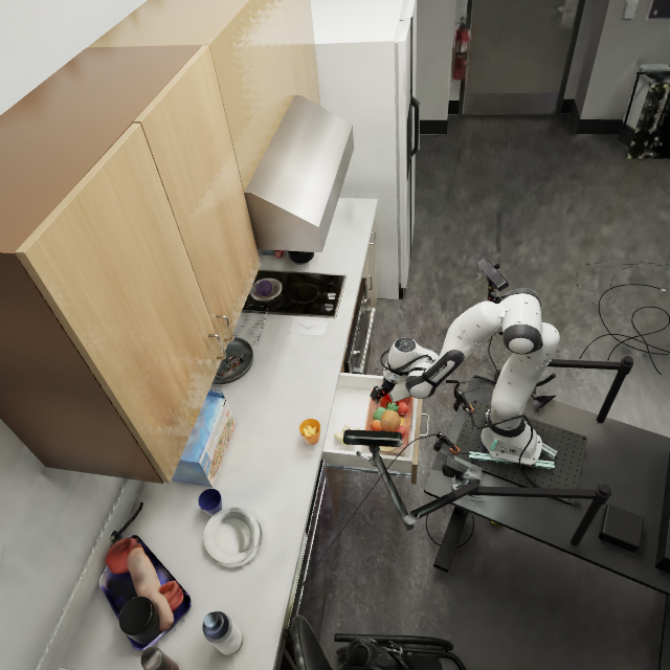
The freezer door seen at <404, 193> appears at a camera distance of 10.3 feet.
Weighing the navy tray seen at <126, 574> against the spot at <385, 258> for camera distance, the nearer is the navy tray seen at <126, 574>.
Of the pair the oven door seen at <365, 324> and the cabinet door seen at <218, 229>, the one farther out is the oven door.
